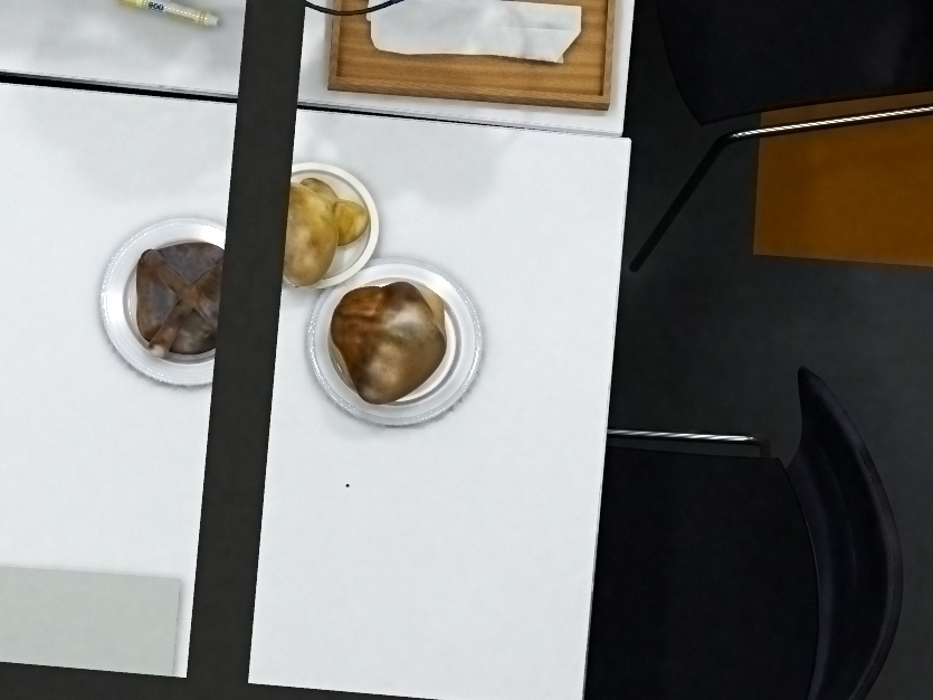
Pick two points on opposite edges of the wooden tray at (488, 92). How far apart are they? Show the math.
Physical size ≈ 31.0 cm
Edge pixels: (328, 81), (610, 102)
Apparent size = √((610 - 328)² + (102 - 81)²) = 283 px
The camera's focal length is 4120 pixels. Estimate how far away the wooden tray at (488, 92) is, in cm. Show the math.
Depth = focal length × physical size / apparent size = 4120 × 31.0 / 283 = 451.3 cm
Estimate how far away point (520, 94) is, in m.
4.530
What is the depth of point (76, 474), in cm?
444.8
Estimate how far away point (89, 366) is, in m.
4.476
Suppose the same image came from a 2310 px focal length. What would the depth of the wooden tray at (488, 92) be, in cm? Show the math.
Depth = focal length × physical size / apparent size = 2310 × 31.0 / 283 = 253.0 cm
